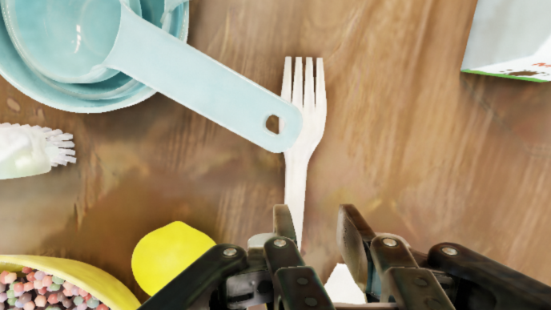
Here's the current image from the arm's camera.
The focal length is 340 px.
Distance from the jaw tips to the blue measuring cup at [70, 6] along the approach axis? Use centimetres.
~4.4 centimetres

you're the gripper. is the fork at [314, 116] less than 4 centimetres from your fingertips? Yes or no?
no

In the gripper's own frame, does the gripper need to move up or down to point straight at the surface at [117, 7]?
up

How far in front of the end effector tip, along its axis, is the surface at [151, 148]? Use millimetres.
~56 millimetres

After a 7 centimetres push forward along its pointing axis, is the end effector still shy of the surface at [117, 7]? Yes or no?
no

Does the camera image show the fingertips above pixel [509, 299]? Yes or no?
yes

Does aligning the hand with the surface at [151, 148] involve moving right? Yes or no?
no

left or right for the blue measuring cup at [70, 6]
left

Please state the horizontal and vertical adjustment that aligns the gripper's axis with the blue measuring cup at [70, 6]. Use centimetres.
12.2 centimetres to the left and 9.8 centimetres up

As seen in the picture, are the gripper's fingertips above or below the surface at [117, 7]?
below

